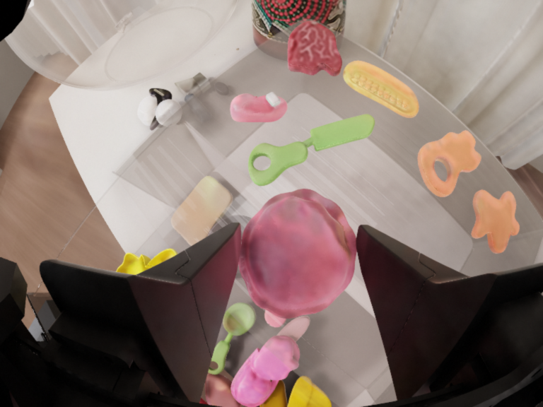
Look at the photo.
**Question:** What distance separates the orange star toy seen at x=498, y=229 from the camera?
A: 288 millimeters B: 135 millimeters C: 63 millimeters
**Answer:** B

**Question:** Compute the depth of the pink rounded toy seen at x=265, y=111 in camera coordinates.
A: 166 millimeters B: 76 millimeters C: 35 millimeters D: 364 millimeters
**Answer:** A

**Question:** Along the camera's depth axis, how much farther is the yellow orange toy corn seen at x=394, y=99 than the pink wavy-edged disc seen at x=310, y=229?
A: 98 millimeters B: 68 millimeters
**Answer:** B

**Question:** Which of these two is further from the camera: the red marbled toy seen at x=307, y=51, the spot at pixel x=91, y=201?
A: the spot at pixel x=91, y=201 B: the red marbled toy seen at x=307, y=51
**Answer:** A

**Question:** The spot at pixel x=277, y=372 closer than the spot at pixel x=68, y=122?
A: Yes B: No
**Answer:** A

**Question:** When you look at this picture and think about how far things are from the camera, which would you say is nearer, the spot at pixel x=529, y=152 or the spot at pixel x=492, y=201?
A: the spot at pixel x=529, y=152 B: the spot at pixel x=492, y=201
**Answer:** B

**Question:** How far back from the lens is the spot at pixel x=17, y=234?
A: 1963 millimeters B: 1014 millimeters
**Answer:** B

